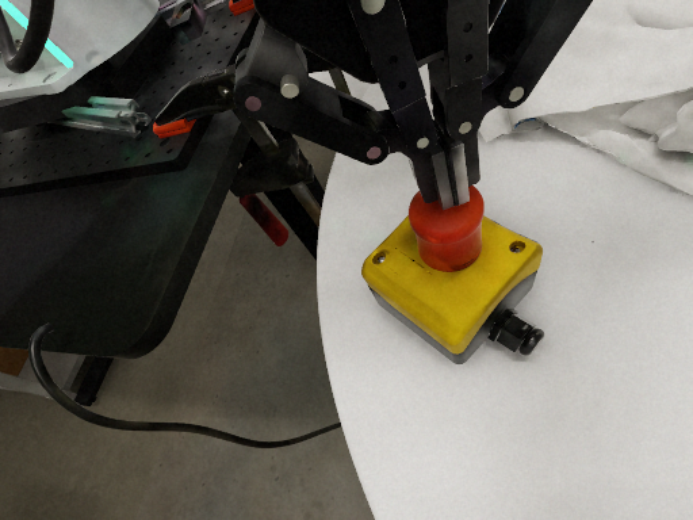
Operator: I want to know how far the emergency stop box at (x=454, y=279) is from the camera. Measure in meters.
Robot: 0.202
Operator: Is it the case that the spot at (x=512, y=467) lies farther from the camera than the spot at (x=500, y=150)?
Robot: No.
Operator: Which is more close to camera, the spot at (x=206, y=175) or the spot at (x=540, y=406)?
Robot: spot at (x=540, y=406)
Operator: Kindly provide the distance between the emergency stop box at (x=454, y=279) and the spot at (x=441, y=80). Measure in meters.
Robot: 0.105
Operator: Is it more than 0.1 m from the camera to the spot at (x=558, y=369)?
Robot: Yes.
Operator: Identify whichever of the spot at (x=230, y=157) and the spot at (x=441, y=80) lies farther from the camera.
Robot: spot at (x=230, y=157)
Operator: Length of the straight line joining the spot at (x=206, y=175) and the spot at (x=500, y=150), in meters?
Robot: 0.243
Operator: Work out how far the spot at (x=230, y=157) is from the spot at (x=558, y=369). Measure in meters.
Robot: 0.281
